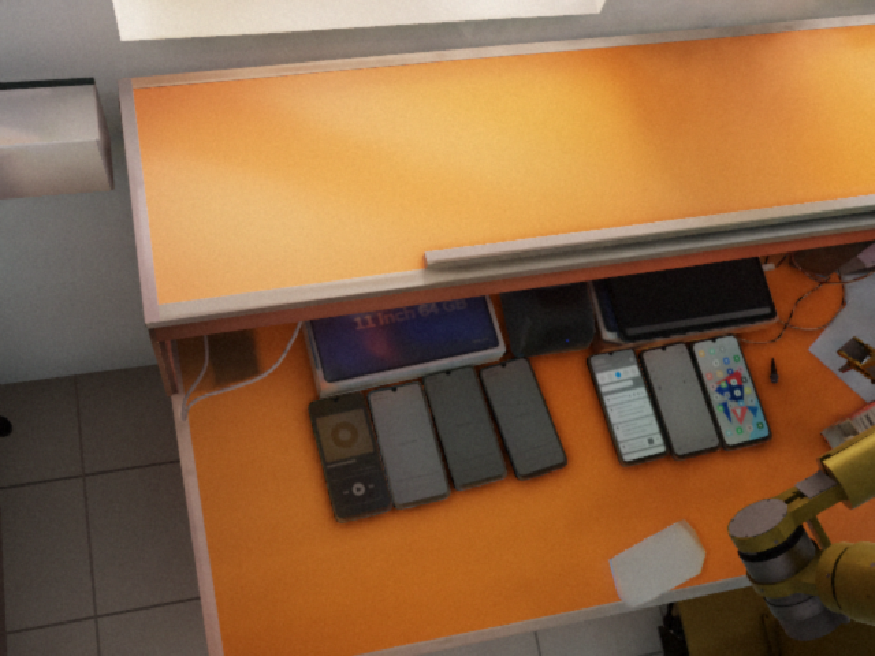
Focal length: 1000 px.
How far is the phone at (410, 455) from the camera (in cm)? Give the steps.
True size ≈ 17.0 cm
Opposite edges: (393, 386), (423, 504)
Size in pixels = √((423 − 393)² + (504 − 386)²) = 122 px
Distance from the camera = focal length × true size / size in pixels = 1000 × 17.0 / 122 = 139.3 cm
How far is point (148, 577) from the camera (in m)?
2.092
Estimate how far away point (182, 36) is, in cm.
116.0
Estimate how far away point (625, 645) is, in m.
2.207
